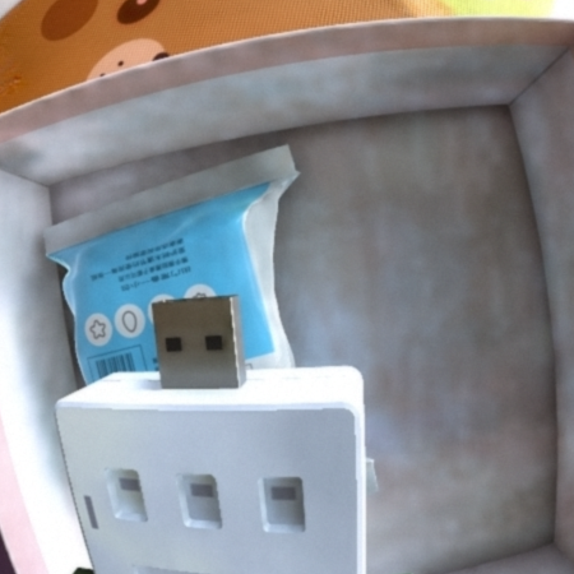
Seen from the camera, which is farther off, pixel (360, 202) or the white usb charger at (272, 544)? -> Of pixel (360, 202) and the white usb charger at (272, 544), the one sitting further away is pixel (360, 202).
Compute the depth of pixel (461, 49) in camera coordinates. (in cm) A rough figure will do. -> The estimated depth of pixel (461, 49) from the camera is 12cm.
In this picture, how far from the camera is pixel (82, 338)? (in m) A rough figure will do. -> Relative to the camera, pixel (82, 338) sits at a depth of 0.13m.
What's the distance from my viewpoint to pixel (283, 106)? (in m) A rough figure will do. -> Pixel (283, 106) appears at a camera distance of 0.15m.
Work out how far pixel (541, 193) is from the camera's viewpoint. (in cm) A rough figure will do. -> Seen from the camera, pixel (541, 193) lies at a depth of 15cm.
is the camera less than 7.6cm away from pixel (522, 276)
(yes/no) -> No
